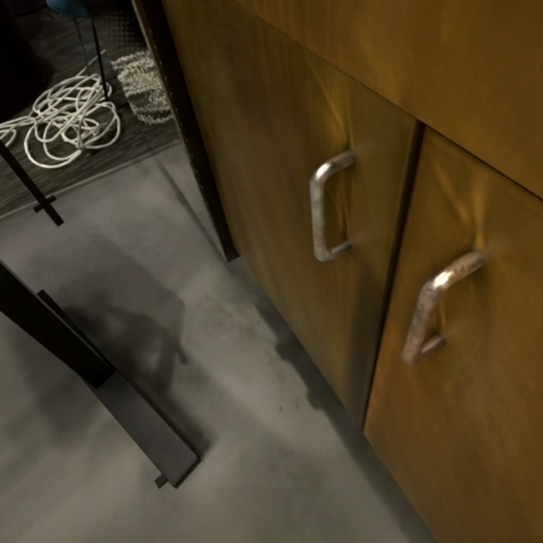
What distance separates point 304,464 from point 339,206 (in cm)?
60.6

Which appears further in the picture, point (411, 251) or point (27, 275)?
point (27, 275)

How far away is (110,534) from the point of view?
754mm

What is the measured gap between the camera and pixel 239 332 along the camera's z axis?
961mm

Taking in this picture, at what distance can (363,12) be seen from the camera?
20.3 cm

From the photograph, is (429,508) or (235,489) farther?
(235,489)

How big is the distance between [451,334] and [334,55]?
19.7 centimetres

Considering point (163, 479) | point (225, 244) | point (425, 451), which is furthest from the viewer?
point (225, 244)

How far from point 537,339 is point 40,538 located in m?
0.899

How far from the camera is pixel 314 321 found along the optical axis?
1.950 ft

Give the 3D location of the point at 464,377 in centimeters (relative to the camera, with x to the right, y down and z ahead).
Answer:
(13.7, 7.5, 29.7)

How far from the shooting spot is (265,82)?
13.76 inches

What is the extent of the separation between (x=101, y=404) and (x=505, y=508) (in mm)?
791

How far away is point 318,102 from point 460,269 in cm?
15.4

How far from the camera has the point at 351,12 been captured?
0.210 m

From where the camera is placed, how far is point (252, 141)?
0.453 meters

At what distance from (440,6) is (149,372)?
2.958 ft

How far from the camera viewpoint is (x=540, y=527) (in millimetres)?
305

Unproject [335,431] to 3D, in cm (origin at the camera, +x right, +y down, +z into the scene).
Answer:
(12.3, 30.8, 81.0)

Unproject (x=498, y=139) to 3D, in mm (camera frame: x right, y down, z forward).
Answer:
(95, -55, 170)

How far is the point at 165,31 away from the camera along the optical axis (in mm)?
545

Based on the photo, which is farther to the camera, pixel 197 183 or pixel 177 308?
pixel 177 308

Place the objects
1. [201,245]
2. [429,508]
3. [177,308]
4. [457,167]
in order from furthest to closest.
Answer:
[201,245] > [177,308] > [429,508] > [457,167]
